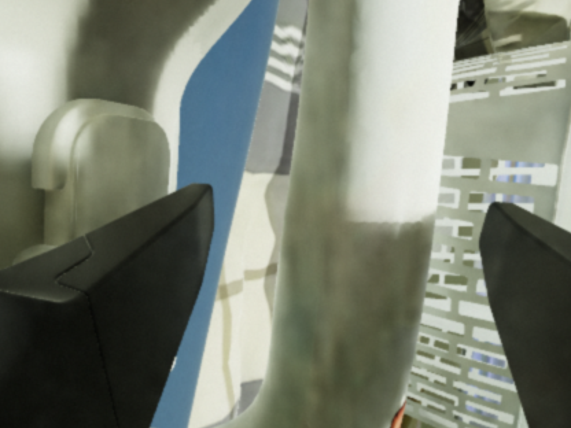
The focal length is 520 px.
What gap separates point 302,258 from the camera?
8.8 cm

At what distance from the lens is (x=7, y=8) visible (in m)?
0.100

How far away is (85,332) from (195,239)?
37mm

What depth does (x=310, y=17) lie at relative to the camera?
0.296ft

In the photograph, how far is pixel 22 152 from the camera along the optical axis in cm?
10.7

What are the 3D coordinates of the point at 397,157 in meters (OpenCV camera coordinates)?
(0.018, -0.009, 0.084)

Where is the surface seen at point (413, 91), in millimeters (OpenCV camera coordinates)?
(20, -19, 84)

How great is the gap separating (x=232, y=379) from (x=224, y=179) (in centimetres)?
14.1

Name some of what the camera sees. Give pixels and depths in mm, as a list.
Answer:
- white laundry basket (489, 117): 534 mm

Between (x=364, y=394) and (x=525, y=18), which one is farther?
(x=525, y=18)

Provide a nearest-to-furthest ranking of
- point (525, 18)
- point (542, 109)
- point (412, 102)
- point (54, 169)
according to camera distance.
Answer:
point (412, 102), point (54, 169), point (542, 109), point (525, 18)

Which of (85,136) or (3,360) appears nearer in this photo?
(3,360)

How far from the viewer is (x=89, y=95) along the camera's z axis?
117mm

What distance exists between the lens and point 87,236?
0.077 meters

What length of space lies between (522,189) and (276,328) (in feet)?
1.603

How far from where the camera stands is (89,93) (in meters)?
0.117

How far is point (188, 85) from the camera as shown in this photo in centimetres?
23.4
